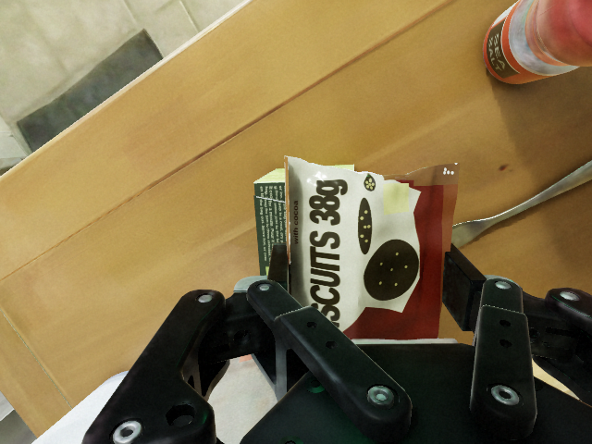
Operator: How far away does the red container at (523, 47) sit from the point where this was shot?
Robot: 21.1 centimetres, roughly.
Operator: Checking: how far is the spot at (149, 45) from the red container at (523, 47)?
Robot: 124.2 centimetres
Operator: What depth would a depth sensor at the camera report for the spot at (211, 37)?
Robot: Looks like 30.7 centimetres.
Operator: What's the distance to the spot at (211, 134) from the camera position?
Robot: About 32.8 centimetres.
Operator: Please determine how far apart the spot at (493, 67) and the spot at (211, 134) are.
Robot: Somewhere around 22.9 centimetres.
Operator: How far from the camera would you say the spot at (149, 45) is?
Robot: It's about 119.6 centimetres away.
